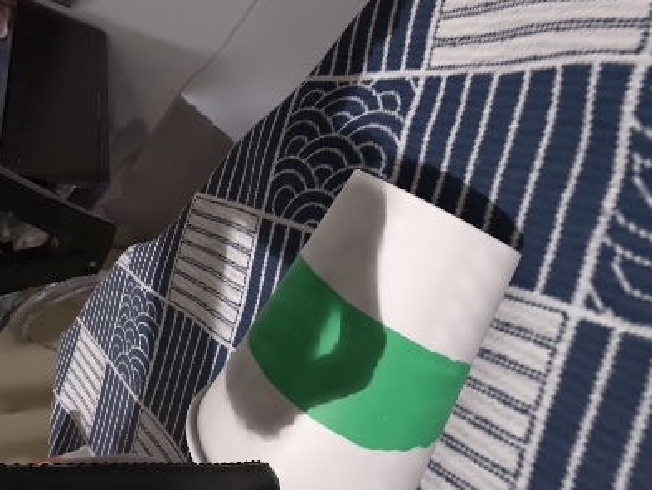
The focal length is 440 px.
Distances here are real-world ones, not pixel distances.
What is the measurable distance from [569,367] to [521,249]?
0.120 ft

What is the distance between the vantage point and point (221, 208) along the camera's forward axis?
0.271 metres

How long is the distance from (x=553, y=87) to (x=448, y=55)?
0.045 metres

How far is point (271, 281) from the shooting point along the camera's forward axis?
0.230m

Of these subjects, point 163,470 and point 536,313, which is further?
point 536,313

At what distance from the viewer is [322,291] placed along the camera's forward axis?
11.7 cm

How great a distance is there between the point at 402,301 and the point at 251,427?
0.051m

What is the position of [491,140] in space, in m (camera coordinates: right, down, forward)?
(0.058, -0.037, 0.155)

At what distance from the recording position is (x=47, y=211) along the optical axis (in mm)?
110

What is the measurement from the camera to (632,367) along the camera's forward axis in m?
0.121

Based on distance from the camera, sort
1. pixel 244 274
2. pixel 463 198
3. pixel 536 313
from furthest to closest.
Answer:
pixel 244 274
pixel 463 198
pixel 536 313

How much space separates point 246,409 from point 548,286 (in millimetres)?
95

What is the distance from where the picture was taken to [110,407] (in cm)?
34.3

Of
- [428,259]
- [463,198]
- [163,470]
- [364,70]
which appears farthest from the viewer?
[364,70]

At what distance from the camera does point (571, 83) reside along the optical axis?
136mm

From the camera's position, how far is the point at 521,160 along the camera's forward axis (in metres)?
0.147

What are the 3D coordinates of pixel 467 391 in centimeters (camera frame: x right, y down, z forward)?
(4.6, 4.8, 15.1)

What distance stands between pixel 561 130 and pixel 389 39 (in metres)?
0.088

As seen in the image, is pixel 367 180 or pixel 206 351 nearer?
pixel 367 180

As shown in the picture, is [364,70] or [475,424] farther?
[364,70]

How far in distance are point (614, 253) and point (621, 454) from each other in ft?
0.172

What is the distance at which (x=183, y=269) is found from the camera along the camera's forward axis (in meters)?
0.287

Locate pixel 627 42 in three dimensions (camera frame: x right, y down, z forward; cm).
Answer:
(8.7, -5.8, 12.7)
